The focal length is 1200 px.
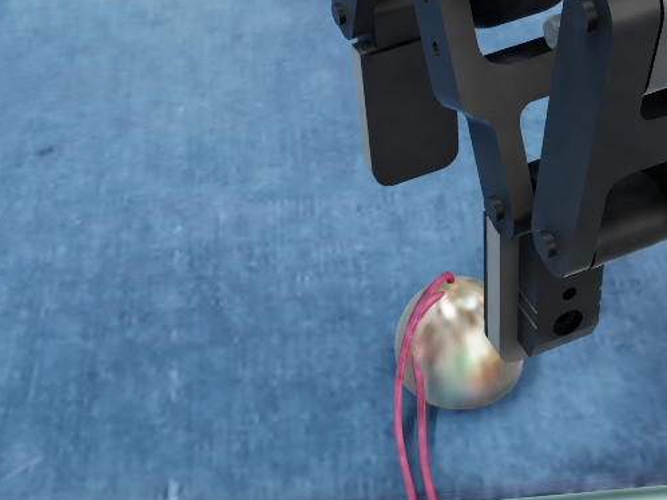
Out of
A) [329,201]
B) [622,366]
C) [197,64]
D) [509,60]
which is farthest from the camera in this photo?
[197,64]

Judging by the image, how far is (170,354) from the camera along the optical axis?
30.8 cm

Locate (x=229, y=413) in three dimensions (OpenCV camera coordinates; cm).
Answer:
(-2.5, 4.0, 29.2)

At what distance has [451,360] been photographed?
0.278 meters

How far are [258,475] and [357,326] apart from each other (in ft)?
0.167

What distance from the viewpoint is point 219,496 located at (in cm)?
27.5

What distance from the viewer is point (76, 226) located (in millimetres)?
348

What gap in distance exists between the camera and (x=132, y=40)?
16.37 inches

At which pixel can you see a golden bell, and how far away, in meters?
(456,365), 0.278 meters

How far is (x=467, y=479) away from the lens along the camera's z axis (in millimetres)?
272

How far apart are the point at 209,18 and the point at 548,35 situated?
0.269 metres

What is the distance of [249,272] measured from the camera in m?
0.328

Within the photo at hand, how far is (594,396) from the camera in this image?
286 millimetres

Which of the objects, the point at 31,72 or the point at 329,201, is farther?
the point at 31,72

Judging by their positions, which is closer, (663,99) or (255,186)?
(663,99)

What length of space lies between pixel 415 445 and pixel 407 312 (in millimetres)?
32

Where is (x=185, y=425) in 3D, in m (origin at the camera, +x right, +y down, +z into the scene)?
(-0.036, 0.043, 0.291)

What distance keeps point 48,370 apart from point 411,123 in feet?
0.372
